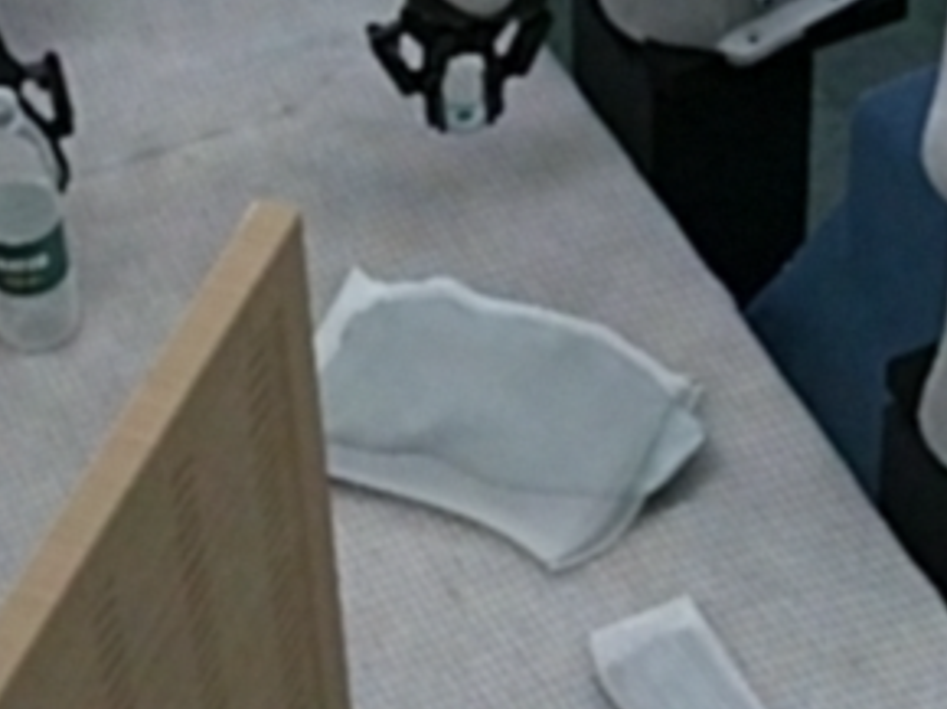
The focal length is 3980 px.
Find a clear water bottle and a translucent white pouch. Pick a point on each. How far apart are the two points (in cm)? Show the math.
Clear water bottle: pixel (8, 191), depth ≈ 274.7 cm
Translucent white pouch: pixel (579, 432), depth ≈ 270.2 cm
Offset across the image ≈ 42.6 cm
Depth offset = 274.7 - 270.2 = 4.5 cm
Straight-line distance = sqrt(offset across the image^2 + depth offset^2) = sqrt(42.6^2 + 4.5^2) = 42.8 cm
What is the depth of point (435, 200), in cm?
295.0
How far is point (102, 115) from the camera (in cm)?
303.1
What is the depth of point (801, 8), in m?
3.032
